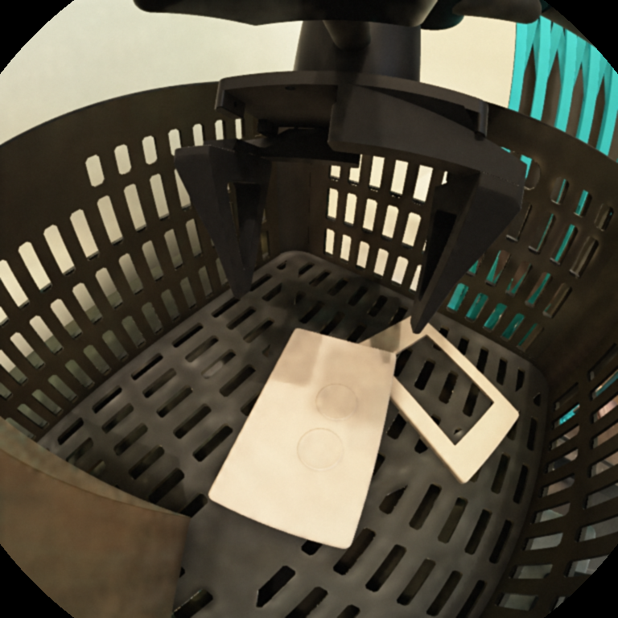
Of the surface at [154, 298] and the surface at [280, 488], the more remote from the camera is the surface at [154, 298].
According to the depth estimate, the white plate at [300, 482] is 10.7 centimeters from the camera.
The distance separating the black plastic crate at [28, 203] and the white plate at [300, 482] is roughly 19.7 centimeters.
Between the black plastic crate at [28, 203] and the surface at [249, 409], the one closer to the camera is the black plastic crate at [28, 203].
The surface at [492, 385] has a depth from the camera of 16.1 centimeters.
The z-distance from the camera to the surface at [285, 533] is 10.2 centimeters.
